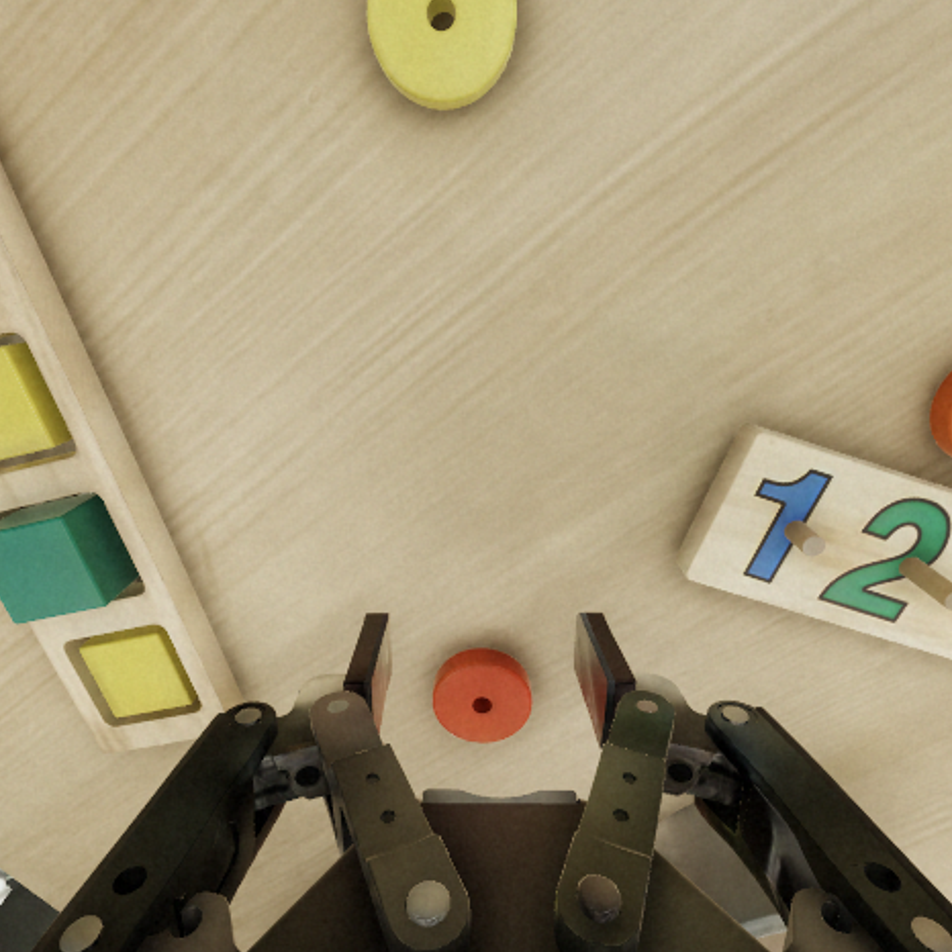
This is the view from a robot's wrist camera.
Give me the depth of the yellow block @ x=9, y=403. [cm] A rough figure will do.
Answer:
about 18 centimetres
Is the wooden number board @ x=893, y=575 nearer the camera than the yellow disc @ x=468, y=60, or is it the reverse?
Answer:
the yellow disc
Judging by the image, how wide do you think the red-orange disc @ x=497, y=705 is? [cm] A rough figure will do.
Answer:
about 4 centimetres
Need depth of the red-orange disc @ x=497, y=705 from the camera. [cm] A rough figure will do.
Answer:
about 22 centimetres
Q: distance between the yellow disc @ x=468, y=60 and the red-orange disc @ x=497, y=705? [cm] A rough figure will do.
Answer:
about 20 centimetres
